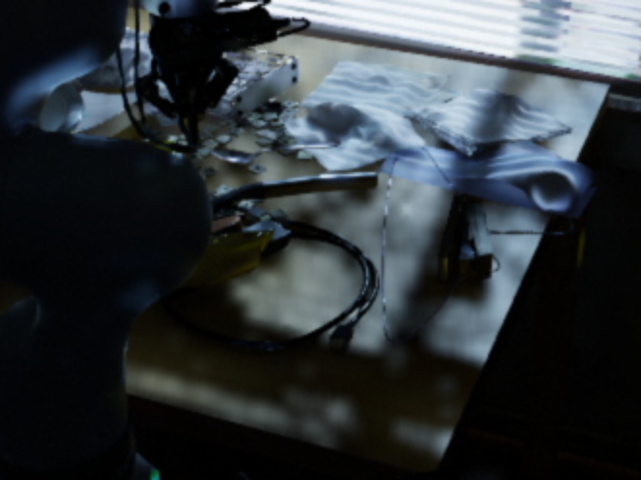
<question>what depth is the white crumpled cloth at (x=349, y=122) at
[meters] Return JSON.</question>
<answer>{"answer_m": 1.81}</answer>
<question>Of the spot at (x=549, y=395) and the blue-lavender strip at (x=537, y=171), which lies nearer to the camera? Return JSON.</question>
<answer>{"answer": "blue-lavender strip at (x=537, y=171)"}</answer>
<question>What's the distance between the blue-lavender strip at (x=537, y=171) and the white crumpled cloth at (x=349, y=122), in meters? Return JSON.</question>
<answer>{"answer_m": 0.29}</answer>
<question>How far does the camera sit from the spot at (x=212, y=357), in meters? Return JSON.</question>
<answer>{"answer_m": 1.40}</answer>
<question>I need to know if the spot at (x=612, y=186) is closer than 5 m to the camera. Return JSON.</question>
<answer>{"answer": true}</answer>
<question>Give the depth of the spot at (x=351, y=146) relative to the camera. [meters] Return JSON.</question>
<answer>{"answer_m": 1.77}</answer>
